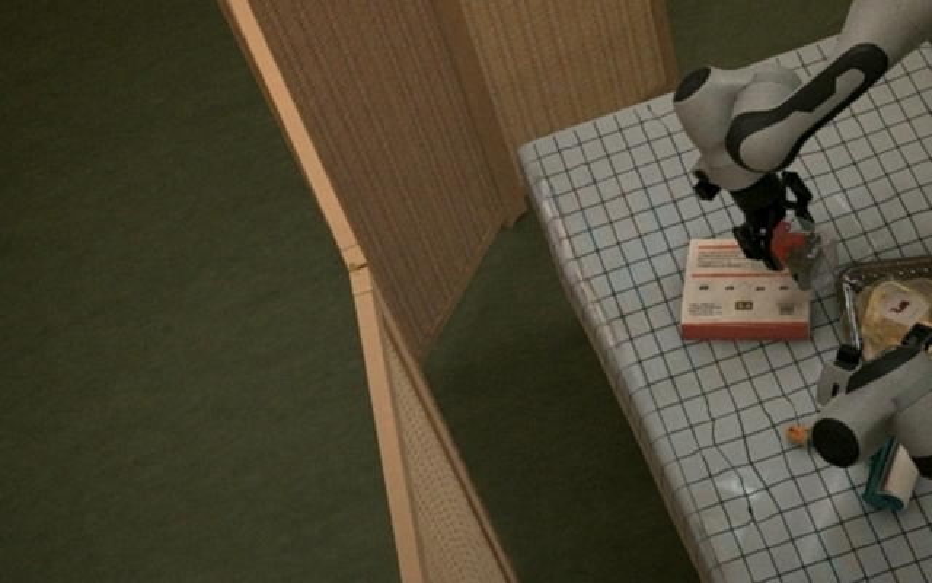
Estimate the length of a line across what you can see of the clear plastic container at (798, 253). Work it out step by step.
Physical size ≈ 10.7 cm
Edge pixels: (782, 285), (814, 224)
Size in pixels = √((814 - 782)² + (285 - 224)²) = 69 px
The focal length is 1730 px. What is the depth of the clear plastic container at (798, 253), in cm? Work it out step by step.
Depth = focal length · physical size / size in pixels = 1730 · 10.7 / 69 = 268.3 cm
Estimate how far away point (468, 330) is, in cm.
378.7
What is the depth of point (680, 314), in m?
2.81
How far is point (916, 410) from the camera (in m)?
2.15
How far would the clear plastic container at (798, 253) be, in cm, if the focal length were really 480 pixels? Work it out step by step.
Depth = focal length · physical size / size in pixels = 480 · 10.7 / 69 = 74.4 cm
